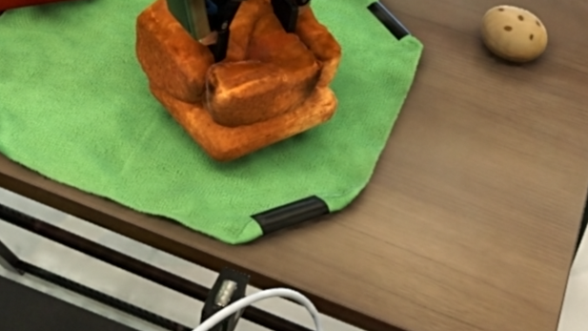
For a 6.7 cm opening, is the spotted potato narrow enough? yes
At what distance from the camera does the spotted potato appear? 85.0 cm
